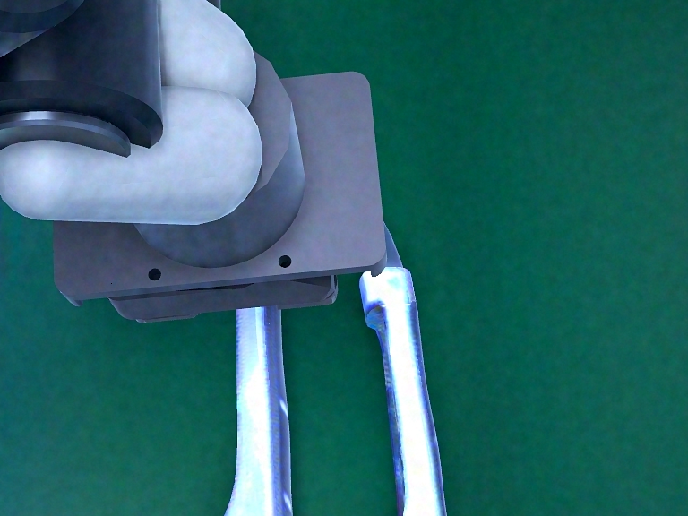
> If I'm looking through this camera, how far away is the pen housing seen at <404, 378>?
55.1 centimeters
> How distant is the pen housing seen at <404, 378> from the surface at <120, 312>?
13.5 centimeters
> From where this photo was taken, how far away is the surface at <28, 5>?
28.3 centimeters
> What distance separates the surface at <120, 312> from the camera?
45.8 centimeters
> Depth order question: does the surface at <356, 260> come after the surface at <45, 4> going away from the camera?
Yes
